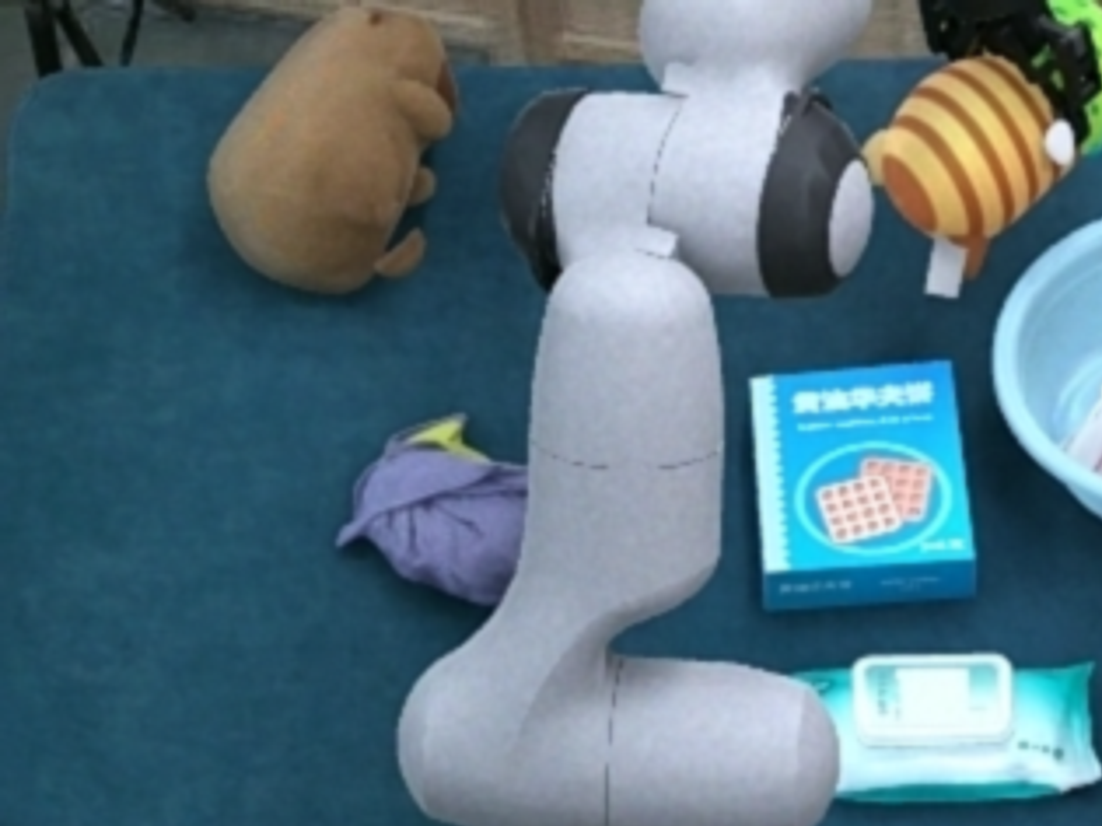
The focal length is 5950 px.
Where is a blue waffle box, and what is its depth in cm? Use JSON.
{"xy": [837, 523], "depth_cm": 393.0}
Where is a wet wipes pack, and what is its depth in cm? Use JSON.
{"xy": [921, 712], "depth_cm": 383.5}
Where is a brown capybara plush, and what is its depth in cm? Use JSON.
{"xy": [313, 166], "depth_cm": 402.3}
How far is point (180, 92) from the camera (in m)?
4.190
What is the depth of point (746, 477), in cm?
400.6
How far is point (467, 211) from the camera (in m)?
4.132
